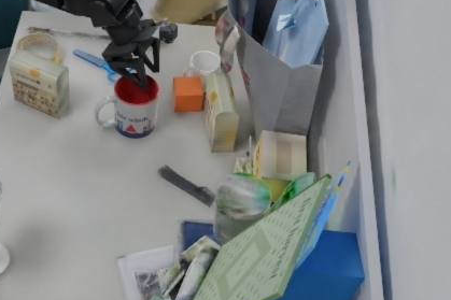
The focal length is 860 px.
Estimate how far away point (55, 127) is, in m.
1.627
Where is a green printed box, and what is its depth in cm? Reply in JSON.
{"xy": [243, 284], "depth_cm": 119.4}
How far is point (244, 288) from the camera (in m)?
1.178
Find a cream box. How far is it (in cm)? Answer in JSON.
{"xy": [42, 86], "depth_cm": 158.5}
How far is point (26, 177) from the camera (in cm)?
154.5
